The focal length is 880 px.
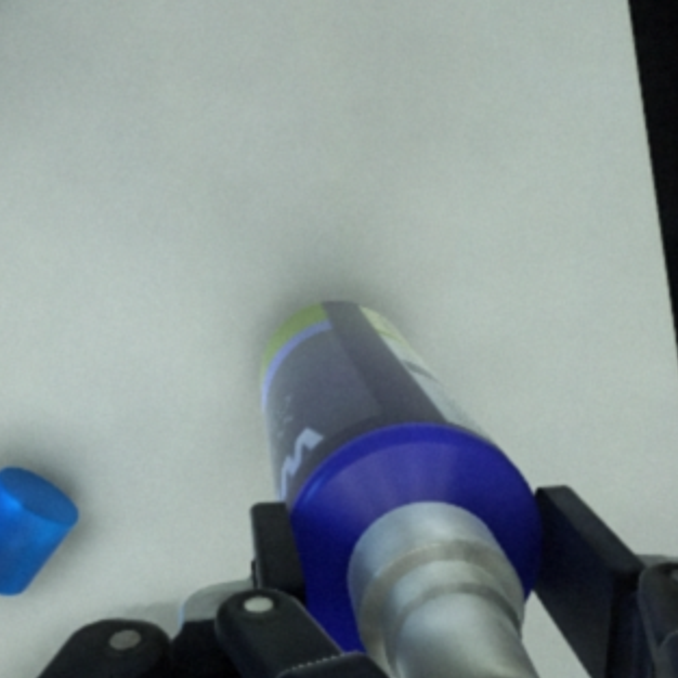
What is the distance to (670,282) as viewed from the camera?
0.867m

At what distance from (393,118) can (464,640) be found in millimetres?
207

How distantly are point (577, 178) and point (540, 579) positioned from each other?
17.5 centimetres

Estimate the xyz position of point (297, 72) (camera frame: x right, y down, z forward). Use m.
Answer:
(-0.013, -0.084, 0.287)

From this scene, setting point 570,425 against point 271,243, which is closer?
point 271,243

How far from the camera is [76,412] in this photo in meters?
0.302

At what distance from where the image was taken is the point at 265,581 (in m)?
0.131

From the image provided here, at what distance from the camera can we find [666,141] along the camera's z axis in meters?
1.080

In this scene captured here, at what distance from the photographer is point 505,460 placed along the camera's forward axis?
16.3 centimetres

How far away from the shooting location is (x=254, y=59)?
28.5 centimetres

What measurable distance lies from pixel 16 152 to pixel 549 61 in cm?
17.4

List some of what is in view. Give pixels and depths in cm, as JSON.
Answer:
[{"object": "blue toy block", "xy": [33, 531], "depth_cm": 27.9}]

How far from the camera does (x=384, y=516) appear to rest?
153 millimetres

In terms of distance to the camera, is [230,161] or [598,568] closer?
[598,568]

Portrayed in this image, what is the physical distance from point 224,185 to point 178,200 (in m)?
0.016

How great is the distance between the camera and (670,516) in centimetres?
33.9

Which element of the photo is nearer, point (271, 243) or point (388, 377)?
point (388, 377)

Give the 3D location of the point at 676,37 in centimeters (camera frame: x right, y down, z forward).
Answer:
(38.6, -34.3, 105.6)
